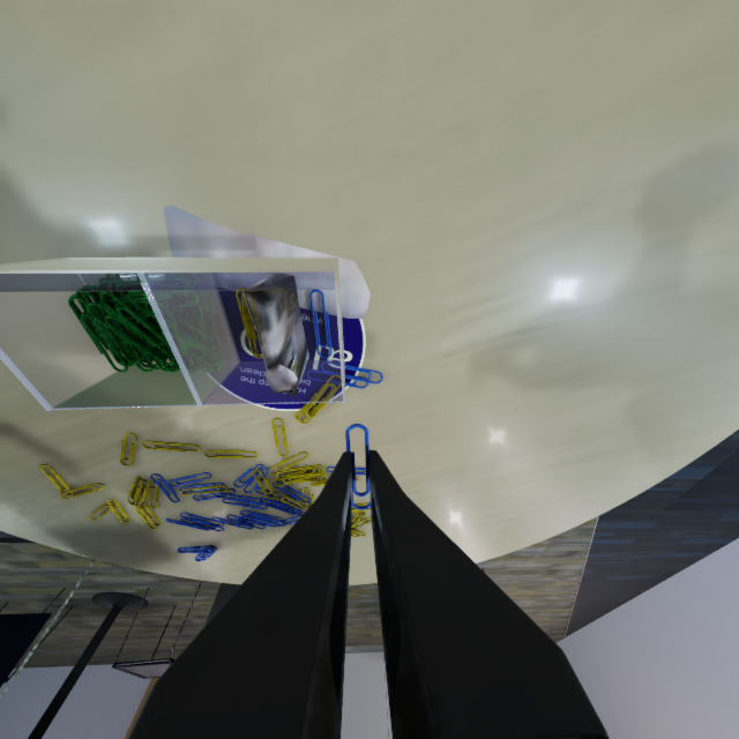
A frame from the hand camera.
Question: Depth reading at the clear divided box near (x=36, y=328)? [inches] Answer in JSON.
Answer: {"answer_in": 5.0}

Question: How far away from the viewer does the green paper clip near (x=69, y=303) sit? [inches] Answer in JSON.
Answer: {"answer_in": 5.4}

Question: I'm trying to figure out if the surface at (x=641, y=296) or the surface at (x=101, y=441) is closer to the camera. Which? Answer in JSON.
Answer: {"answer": "surface at (x=641, y=296)"}

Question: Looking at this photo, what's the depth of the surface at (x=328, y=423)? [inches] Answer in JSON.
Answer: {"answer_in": 8.6}

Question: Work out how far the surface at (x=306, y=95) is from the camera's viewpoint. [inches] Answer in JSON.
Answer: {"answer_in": 4.5}

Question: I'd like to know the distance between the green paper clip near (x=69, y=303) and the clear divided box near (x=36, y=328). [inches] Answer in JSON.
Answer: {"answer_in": 0.8}

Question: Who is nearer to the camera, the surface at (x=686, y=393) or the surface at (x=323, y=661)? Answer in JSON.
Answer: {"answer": "surface at (x=323, y=661)"}

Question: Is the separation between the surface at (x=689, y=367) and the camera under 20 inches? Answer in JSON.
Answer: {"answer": true}

